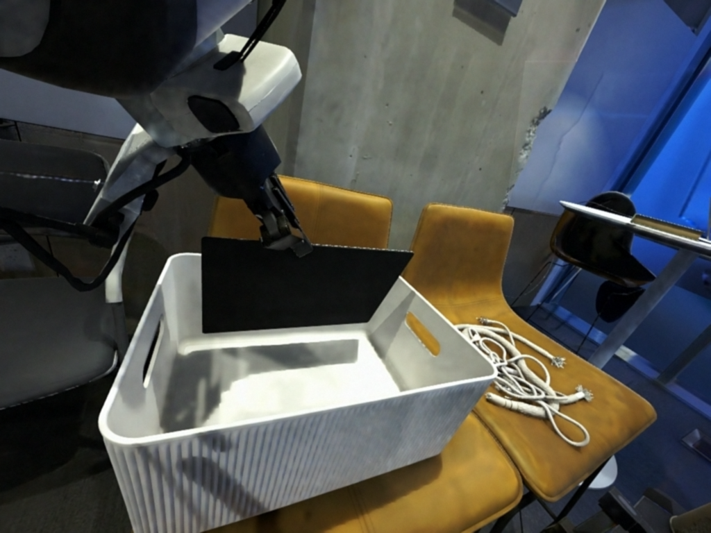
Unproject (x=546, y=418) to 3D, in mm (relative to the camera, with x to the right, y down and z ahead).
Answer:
(353, 281, 506)

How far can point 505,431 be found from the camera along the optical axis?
426 millimetres

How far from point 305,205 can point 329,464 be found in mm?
427

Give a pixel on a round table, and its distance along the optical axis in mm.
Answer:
[684, 259], 1000 mm

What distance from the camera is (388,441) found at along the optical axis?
0.30 meters

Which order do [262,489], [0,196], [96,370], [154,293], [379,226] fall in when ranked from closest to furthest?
[262,489] < [154,293] < [379,226] < [96,370] < [0,196]

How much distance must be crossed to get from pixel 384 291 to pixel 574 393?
1.572 ft

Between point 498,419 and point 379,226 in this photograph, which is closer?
point 498,419

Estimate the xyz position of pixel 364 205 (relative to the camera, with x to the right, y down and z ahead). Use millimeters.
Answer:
(19, -131, 592)

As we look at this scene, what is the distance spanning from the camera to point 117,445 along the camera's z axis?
6.65 inches

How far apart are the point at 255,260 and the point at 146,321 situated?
0.423 ft

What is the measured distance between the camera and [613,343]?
1171mm

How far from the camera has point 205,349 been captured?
0.45m

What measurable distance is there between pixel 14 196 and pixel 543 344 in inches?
58.76

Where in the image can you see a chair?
[630, 286]

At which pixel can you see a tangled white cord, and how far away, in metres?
[496, 358], 0.604 metres

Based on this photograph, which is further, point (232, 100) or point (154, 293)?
point (154, 293)

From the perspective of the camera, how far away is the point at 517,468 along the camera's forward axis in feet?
1.27

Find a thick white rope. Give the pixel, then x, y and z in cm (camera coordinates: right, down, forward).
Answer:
[508, 403], at (26.8, 24.0, 48.0)

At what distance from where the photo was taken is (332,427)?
0.800ft

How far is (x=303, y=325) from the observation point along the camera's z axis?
49.8 cm
